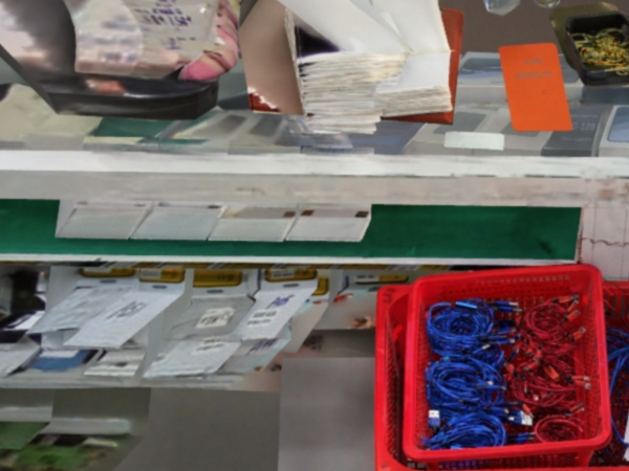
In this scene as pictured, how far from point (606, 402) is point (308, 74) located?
52.9cm

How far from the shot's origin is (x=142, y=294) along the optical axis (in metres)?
3.525

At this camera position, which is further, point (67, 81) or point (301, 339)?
point (301, 339)

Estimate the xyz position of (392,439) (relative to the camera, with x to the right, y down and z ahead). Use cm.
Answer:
(9.5, 24.7, 338.3)

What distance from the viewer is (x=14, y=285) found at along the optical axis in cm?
358.4

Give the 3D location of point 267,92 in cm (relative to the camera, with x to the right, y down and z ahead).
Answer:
(-5.7, -17.6, 343.7)

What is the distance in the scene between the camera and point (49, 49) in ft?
11.239

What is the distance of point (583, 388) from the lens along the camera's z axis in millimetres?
3340

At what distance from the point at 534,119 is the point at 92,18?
21.69 inches

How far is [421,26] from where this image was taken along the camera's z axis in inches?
133.85

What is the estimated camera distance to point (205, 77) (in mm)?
3371

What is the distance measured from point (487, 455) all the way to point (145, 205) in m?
0.569

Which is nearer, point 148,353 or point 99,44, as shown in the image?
point 99,44

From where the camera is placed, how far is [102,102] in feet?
11.117

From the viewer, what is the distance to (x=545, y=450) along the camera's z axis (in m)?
3.228

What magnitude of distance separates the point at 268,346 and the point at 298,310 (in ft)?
0.198

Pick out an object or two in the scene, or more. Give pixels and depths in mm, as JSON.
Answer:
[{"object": "orange card", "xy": [529, 72], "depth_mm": 3448}]
